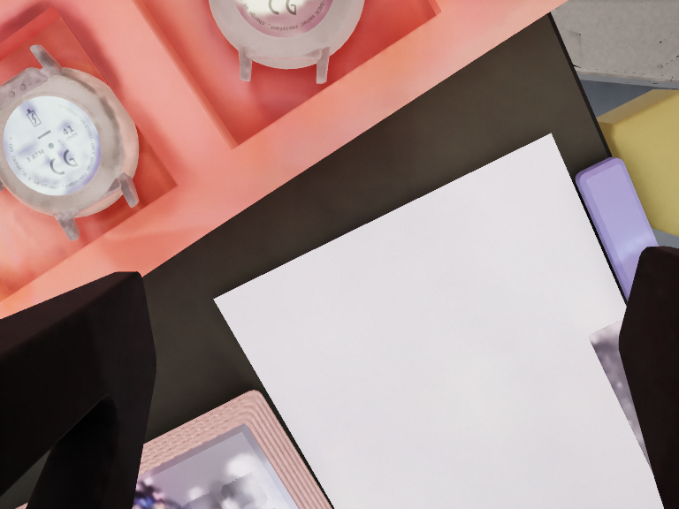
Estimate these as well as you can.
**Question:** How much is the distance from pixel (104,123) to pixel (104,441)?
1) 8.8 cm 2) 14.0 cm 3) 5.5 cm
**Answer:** 2)

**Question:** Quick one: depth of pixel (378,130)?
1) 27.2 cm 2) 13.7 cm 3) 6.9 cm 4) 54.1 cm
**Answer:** 1)

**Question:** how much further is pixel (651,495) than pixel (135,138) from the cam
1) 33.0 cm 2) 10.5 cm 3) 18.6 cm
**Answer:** 2)

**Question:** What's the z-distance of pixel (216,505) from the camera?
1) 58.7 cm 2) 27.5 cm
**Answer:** 2)

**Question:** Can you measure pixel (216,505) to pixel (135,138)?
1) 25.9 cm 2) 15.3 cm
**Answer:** 2)

